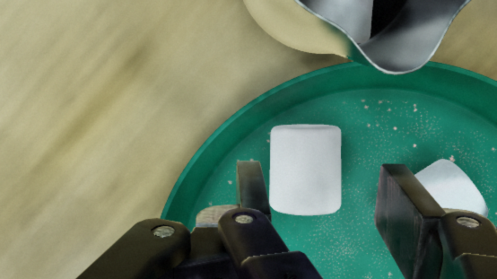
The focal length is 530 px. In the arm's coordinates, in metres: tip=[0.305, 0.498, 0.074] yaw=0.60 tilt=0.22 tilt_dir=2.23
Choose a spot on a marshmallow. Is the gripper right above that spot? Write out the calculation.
Marshmallow: at (314, 178)
Going straight down, the gripper lands at: (305, 173)
Error right in the image ≈ 0.004 m
Error up in the image ≈ -0.001 m
Image right, in the arm's axes = (cos(yaw), sin(yaw)) = (cos(0.60), sin(0.60)) = (0.825, 0.565)
Image up, in the arm's axes = (-sin(yaw), cos(yaw)) = (-0.565, 0.825)
Move = error right * image right + error up * image up = 0.004 * (0.825, 0.565) + (-0.001) * (-0.565, 0.825) = (0.004, 0.001) m
Goal = tip + move = (0.305, 0.498) + (0.004, 0.001) = (0.309, 0.499) m
Length of the move = sqrt(0.004^2 + 0.001^2) = 0.004 m
Lined up (within 0.02 m)? 0.004 < 0.02, so yes
